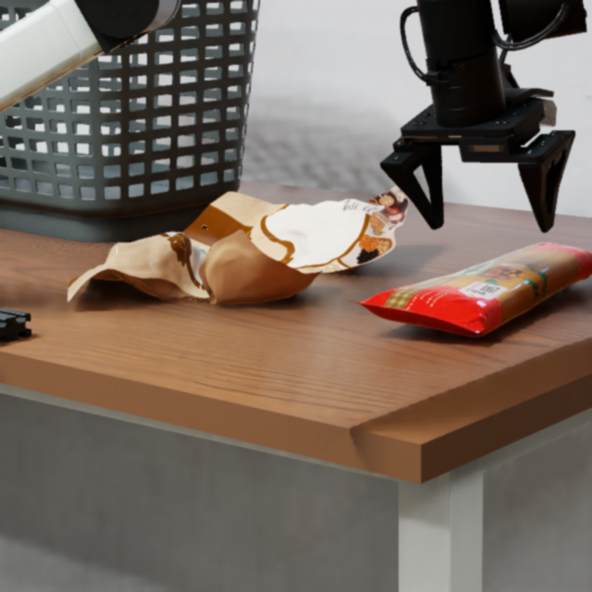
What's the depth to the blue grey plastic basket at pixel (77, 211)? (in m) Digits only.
1.75
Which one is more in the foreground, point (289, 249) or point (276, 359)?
point (276, 359)
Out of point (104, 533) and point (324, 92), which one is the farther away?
point (104, 533)
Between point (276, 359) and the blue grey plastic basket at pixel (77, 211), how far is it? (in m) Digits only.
0.54
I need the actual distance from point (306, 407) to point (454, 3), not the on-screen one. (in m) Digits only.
0.36
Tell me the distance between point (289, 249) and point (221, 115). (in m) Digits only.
0.23
